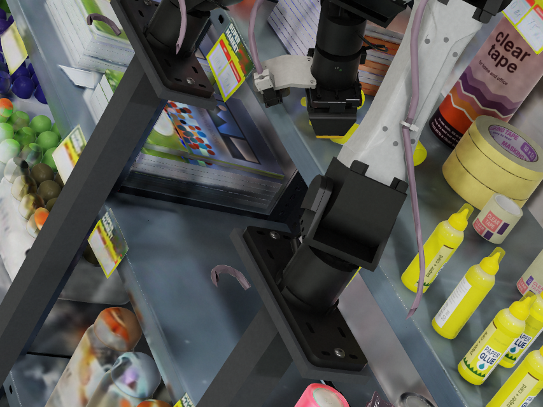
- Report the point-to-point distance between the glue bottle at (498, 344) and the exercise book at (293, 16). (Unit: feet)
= 2.2
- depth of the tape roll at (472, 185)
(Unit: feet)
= 6.0
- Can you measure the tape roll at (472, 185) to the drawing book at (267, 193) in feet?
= 2.0
